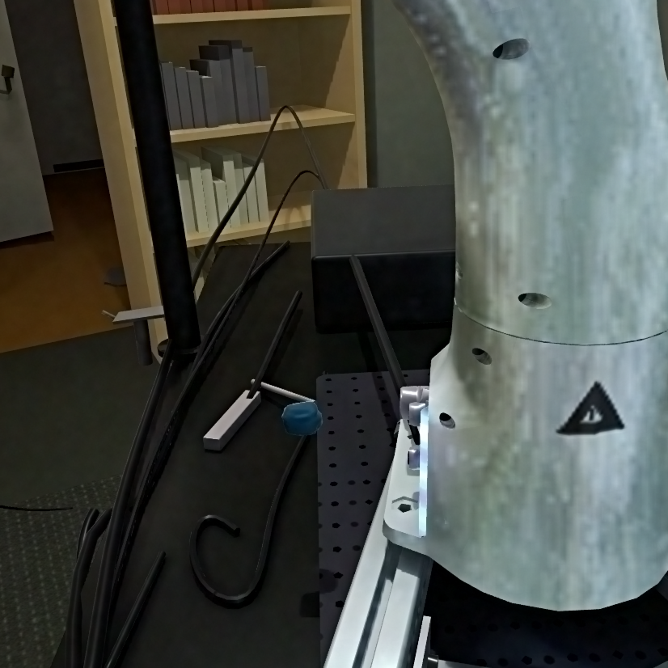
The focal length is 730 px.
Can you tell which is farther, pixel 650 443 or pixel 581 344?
pixel 650 443

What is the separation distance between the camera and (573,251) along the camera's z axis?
0.994ft

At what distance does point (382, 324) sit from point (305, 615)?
0.275m

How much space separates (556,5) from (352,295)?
614mm

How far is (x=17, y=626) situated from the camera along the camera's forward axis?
4.801ft

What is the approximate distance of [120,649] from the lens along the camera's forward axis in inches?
16.73

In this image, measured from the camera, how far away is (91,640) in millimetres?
421

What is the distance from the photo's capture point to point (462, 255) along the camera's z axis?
348 millimetres

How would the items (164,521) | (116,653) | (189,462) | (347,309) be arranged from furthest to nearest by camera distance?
1. (347,309)
2. (189,462)
3. (164,521)
4. (116,653)

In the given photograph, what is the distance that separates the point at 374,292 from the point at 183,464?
0.336 m

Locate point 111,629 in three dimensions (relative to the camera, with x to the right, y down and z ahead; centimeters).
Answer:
(-13.9, 18.4, 45.0)

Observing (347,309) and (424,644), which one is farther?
(347,309)

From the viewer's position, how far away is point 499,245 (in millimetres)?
320

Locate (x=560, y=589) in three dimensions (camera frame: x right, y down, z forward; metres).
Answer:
(0.113, 0.128, 0.358)

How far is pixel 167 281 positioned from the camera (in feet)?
2.584

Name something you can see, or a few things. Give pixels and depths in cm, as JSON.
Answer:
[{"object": "white rectangular block", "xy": [217, 436], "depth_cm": 63.5}, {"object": "black cord", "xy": [265, 365], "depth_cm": 75.1}]

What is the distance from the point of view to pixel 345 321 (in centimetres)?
87.1

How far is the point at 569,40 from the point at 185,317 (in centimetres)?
60.5
